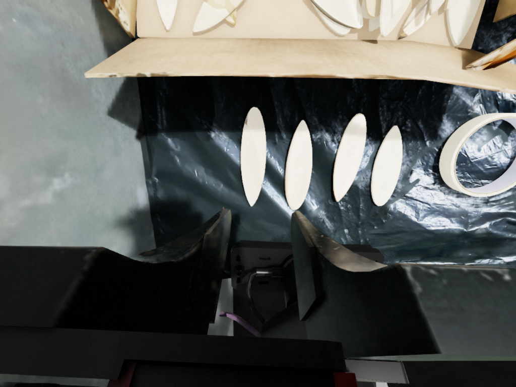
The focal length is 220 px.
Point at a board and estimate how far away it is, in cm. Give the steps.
Position in the image: (356, 132)
Opposite edges: (337, 201), (360, 113)
Size in the image = sqrt((360 - 337)^2 + (201 - 113)^2) = 91 px
Actual size ≈ 10.5 cm
Depth = focal length * actual size / size in the image = 220 * 10.5 / 91 = 25.4 cm
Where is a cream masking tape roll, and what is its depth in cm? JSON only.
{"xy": [499, 184], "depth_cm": 25.4}
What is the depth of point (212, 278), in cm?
10.8
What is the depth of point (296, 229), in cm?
12.3
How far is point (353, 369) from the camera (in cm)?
6.6
